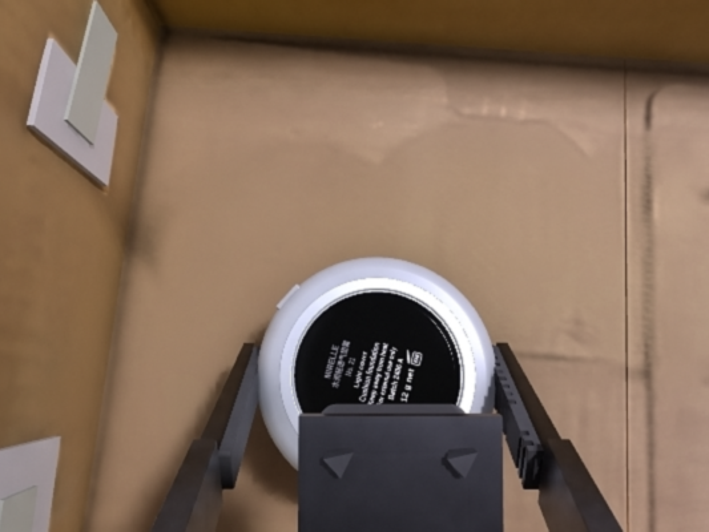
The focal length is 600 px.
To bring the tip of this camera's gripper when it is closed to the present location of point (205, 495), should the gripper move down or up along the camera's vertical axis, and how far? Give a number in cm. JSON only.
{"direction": "down", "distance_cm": 2.0}

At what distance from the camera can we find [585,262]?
23.6cm

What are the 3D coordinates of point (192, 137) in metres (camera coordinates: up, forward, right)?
(0.053, 0.248, -0.067)

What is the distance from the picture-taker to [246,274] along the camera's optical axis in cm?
23.7

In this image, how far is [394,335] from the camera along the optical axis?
7.23 inches

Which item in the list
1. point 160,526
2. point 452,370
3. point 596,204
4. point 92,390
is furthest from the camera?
point 596,204

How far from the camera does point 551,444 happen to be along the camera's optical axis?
0.143 meters

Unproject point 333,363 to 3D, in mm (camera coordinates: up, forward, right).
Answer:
(-30, 182, -6)

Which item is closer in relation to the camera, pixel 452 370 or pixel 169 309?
pixel 452 370

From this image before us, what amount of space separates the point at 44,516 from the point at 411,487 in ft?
0.510

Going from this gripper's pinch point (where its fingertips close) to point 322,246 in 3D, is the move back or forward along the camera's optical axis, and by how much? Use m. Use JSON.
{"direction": "forward", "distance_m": 0.039}

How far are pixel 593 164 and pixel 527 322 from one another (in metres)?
0.072

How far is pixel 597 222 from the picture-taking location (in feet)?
0.786

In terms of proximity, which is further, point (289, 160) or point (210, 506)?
point (289, 160)

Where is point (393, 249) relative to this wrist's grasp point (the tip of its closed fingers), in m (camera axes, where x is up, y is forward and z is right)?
(0.038, 0.039, 0.008)

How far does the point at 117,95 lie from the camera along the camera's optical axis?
8.72 inches

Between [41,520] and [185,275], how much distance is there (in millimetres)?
96

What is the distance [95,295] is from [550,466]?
0.533 feet

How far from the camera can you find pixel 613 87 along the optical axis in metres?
0.251

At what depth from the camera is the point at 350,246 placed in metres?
0.238

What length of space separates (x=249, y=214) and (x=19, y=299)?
0.094 meters

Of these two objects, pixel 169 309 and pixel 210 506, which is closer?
pixel 210 506

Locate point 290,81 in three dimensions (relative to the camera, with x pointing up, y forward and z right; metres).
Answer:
(0.078, 0.253, -0.027)

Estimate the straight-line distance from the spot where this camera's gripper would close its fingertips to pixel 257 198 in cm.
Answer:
8.7

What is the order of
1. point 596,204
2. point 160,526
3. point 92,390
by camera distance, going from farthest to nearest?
point 596,204 > point 92,390 > point 160,526

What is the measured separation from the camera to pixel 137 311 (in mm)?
234

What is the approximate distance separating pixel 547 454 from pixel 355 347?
6.4 cm
